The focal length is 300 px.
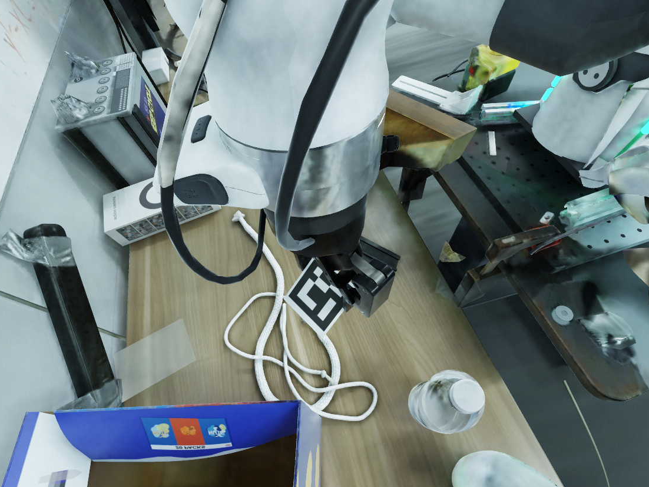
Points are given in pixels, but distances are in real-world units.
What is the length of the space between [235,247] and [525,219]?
523mm

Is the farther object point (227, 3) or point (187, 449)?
point (187, 449)

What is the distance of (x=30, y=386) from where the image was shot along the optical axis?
0.395 metres

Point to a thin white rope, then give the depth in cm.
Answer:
(285,344), 50.1 cm

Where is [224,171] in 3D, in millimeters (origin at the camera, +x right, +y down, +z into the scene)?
(-50, -36, 150)

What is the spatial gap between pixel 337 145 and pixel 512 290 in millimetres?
1125

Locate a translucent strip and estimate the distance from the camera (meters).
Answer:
(151,357), 0.527 meters

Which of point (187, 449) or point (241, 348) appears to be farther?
point (241, 348)

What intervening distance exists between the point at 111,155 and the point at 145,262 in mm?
237

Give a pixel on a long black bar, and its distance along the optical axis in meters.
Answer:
[56,276], 0.452 meters

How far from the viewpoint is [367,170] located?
0.520 feet

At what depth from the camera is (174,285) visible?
1.975 feet

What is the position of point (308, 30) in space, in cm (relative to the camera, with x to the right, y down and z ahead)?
(-0.5, -6.5, 9.4)

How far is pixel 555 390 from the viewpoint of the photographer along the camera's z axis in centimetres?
95.6

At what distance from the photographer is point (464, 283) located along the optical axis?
47.4 cm

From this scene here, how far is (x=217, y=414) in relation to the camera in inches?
10.78

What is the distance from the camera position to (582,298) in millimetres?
384

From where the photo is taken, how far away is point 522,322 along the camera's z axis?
1.077 metres

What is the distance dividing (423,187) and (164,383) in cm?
61.2

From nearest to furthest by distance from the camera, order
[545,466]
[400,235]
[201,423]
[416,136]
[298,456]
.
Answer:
[416,136] → [298,456] → [201,423] → [545,466] → [400,235]
